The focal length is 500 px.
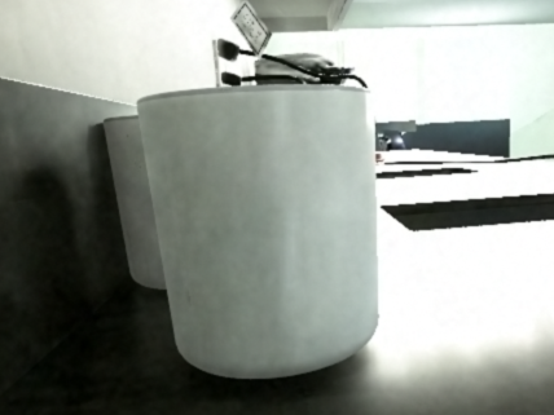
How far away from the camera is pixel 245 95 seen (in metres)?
0.14

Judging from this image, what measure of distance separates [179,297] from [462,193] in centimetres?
46.7

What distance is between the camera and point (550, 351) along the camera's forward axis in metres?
0.15

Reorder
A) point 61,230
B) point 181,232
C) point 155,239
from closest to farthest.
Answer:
point 181,232 < point 61,230 < point 155,239

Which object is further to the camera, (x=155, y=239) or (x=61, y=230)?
(x=155, y=239)

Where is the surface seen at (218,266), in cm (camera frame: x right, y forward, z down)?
(-1.6, 14.9, 1.8)

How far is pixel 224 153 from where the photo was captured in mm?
142

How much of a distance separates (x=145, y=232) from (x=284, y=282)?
0.13 metres

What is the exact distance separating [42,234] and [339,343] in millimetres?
125

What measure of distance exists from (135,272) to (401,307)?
0.14 m

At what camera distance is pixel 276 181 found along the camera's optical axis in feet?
0.47

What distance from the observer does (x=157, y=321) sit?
0.23 metres

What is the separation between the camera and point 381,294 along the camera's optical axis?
0.23 m

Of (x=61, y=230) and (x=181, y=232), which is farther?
(x=61, y=230)

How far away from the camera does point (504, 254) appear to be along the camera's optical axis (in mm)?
277

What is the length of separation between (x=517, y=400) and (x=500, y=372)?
16 mm

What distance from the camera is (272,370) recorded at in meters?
0.15

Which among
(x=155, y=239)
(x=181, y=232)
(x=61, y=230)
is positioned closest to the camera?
(x=181, y=232)

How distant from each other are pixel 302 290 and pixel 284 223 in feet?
0.07

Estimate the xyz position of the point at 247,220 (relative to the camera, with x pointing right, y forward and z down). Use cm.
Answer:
(-0.8, 14.4, 0.4)

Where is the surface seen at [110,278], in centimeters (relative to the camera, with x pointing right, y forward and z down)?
(-8.3, 27.2, 3.7)

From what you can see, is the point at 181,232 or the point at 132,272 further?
the point at 132,272

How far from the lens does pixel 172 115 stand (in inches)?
5.79
